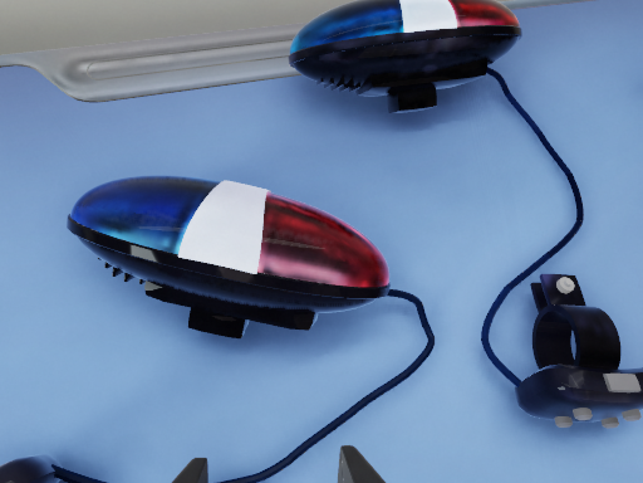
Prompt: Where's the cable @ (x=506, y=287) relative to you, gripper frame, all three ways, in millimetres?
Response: It's 94 mm right, 3 mm up and 90 mm forward.

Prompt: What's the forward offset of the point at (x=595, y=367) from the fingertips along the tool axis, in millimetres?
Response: Roughly 49 mm.

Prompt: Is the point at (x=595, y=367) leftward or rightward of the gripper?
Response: Right, that's it.

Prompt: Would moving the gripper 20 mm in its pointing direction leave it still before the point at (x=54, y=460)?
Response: Yep

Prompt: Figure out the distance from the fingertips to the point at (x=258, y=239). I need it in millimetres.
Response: 63 mm in a straight line.

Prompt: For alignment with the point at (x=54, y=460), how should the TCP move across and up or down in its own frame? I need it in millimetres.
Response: The sideways and vertical offset from the gripper's axis to the point at (x=54, y=460) is 66 mm left and 23 mm down.

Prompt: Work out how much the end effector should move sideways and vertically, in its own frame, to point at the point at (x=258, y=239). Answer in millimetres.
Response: To line the gripper up with the point at (x=258, y=239) in its own frame, it should move 5 mm left and 39 mm up.

